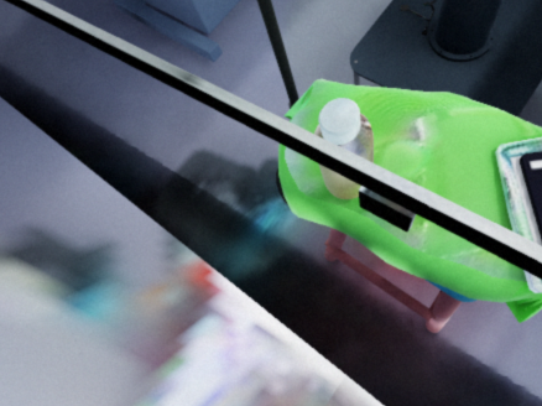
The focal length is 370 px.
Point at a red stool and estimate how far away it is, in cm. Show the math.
Position in the image: (438, 308)
Edge pixels: (326, 247), (449, 318)
Size in the image = √((449 - 326)² + (318 - 247)²) = 142 px
Real size ≈ 36.0 cm
Depth = focal length · real size / size in the image = 370 · 36.0 / 142 = 93.8 cm
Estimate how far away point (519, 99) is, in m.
1.050
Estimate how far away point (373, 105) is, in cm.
62.0
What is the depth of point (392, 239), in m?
0.560
